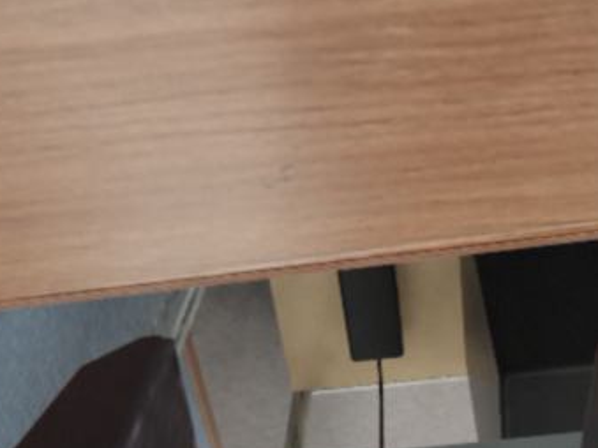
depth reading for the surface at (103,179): 0.145 m
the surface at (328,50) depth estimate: 0.125 m
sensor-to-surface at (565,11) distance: 0.116 m
